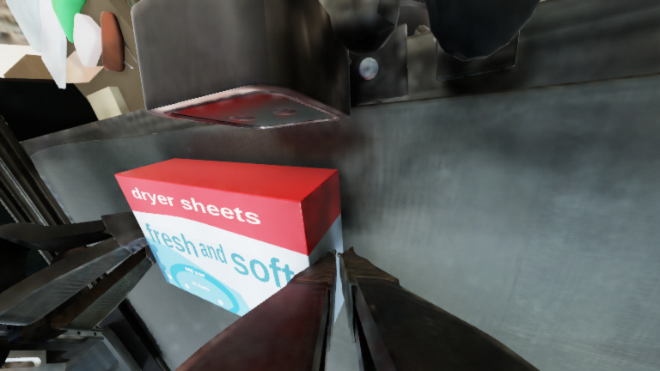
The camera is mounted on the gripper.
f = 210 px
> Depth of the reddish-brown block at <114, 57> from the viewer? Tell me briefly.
The camera is 281mm from the reddish-brown block at <114, 57>.
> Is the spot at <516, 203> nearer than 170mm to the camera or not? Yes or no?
Yes.
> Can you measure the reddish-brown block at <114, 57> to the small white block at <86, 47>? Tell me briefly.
That's roughly 56mm.
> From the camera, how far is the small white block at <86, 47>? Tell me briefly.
Roughly 292mm.
